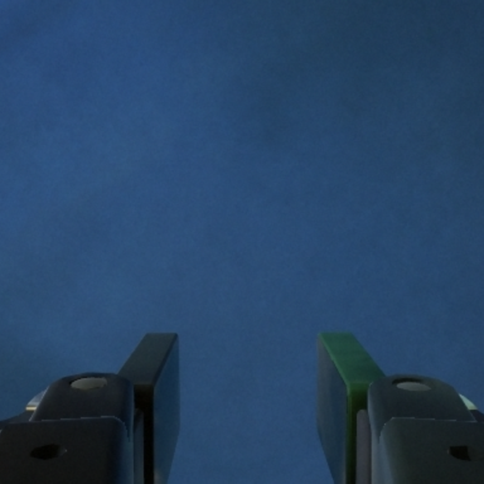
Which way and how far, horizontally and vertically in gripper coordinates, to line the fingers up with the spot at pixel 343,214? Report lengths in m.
Right by 0.042 metres and up by 0.033 metres
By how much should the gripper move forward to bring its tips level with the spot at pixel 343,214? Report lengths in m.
About 0.119 metres
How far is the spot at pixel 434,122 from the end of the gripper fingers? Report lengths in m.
About 0.158 metres
